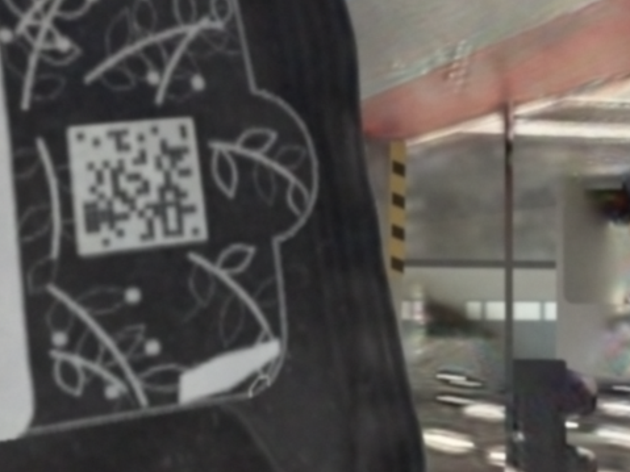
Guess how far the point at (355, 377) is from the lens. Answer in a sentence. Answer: From where the picture was taken, the point at (355, 377) is about 18.7 cm away.
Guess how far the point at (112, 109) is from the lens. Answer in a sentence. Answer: From where the picture was taken, the point at (112, 109) is about 17.1 cm away.
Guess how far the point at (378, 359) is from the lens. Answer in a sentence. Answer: From where the picture was taken, the point at (378, 359) is about 18.7 cm away.
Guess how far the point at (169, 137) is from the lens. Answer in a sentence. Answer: From where the picture was taken, the point at (169, 137) is about 17.4 cm away.
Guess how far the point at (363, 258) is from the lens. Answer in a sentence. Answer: From where the picture was taken, the point at (363, 258) is about 18.6 cm away.
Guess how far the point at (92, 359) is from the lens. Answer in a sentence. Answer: From where the picture was taken, the point at (92, 359) is about 17.1 cm away.
